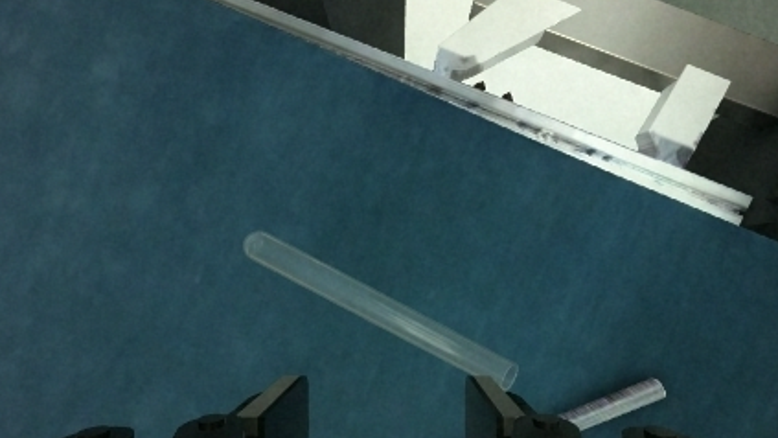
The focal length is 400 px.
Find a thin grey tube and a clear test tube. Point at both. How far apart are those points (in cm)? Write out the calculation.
Thin grey tube: at (644, 389), depth ≈ 26.8 cm
Clear test tube: at (383, 317), depth ≈ 25.8 cm
Gap in the image plane ≈ 18.2 cm
Depth gap = 26.8 - 25.8 = 1.0 cm
Total distance = √(gap in the image plane² + depth gap²) = √(18.2² + 1.0²) = 18.2 cm
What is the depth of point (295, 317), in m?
0.279
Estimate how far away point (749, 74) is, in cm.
31.7
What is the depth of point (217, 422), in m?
0.076
